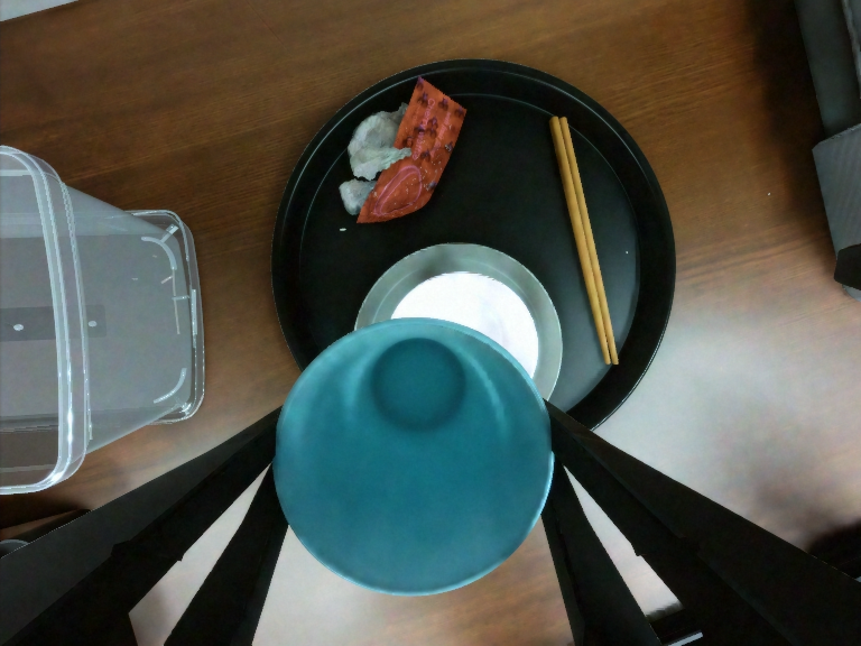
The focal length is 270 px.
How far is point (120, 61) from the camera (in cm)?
23.9
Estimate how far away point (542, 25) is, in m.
0.259
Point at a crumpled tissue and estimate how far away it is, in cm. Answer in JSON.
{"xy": [370, 140], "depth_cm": 22.7}
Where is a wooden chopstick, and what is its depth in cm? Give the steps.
Position in the image: (601, 298)
Edges: (562, 117), (616, 364)
Apparent span = sqrt((616 - 562)^2 + (364 - 117)^2) = 253 px
Physical span ≈ 23.8 cm
Depth = focal length * physical span / apparent span = 270 * 23.8 / 253 = 25.4 cm
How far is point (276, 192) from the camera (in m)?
0.250
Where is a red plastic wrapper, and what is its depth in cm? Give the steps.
Position in the image: (434, 123)
Edges: (389, 219), (444, 94)
Apparent span = sqrt((444 - 389)^2 + (219 - 94)^2) = 137 px
Physical span ≈ 11.8 cm
Depth = focal length * physical span / apparent span = 270 * 11.8 / 137 = 23.3 cm
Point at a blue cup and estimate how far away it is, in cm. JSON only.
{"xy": [412, 432], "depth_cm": 15.2}
